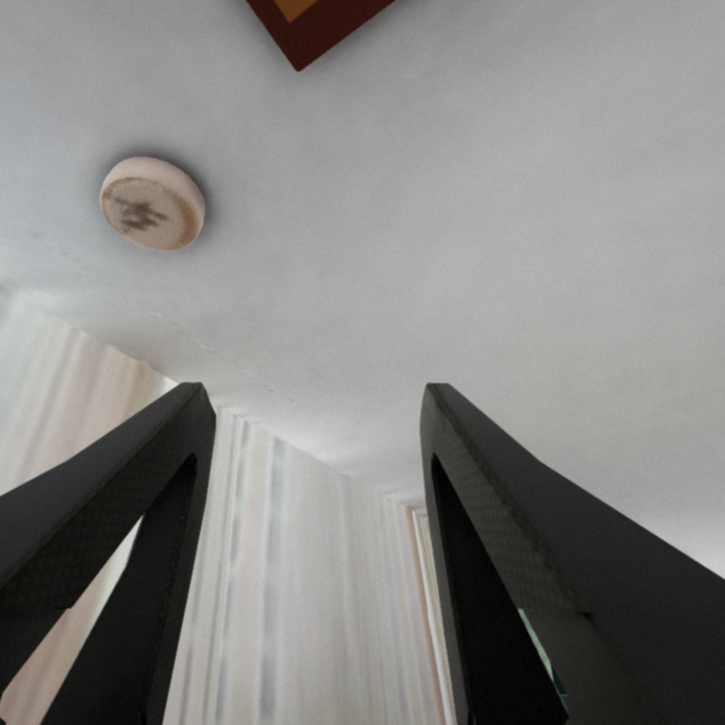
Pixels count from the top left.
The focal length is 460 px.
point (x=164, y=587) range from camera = 0.08 m
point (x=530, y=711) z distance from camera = 0.07 m
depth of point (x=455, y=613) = 0.08 m
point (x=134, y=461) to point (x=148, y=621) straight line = 0.03 m
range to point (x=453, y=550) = 0.08 m
